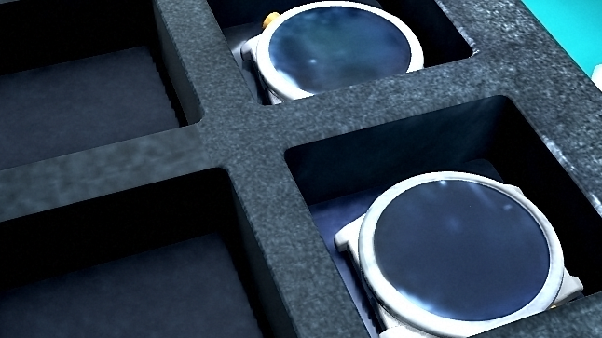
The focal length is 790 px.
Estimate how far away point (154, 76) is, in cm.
24.9
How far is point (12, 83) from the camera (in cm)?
24.4
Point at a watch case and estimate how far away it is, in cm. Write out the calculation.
Location: (493, 238)
Edge pixels: (366, 294), (544, 215)
Span in pixels = sqrt((544 - 366)^2 + (294 - 215)^2) = 195 px
Actual span: about 5.1 cm
Depth = focal length * actual span / span in pixels = 790 * 5.1 / 195 = 20.7 cm
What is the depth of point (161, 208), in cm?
19.6
